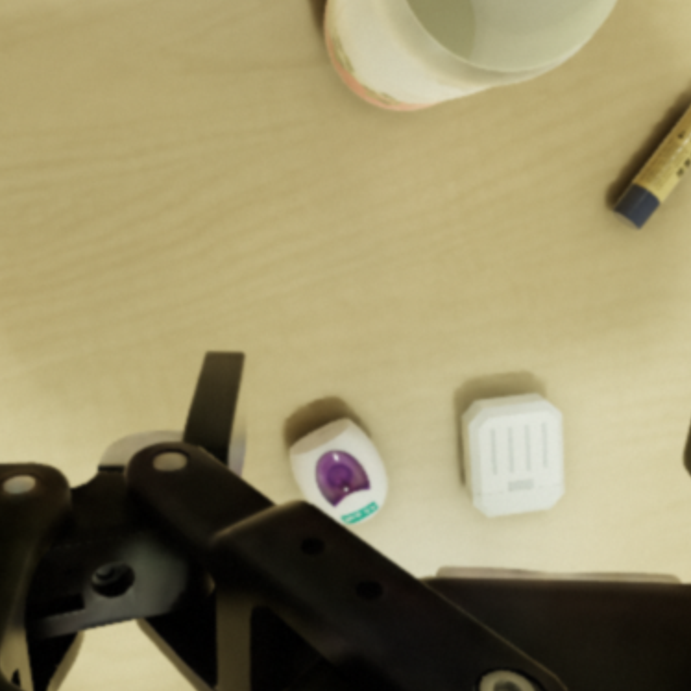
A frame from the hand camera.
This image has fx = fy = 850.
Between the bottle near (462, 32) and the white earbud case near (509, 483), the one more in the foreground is the bottle.
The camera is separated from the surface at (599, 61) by 375 mm.
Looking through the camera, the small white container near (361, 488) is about 382 mm away.
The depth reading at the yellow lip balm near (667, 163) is 372 mm.
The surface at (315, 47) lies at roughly 359 mm from the camera.
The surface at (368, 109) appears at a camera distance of 367 mm.
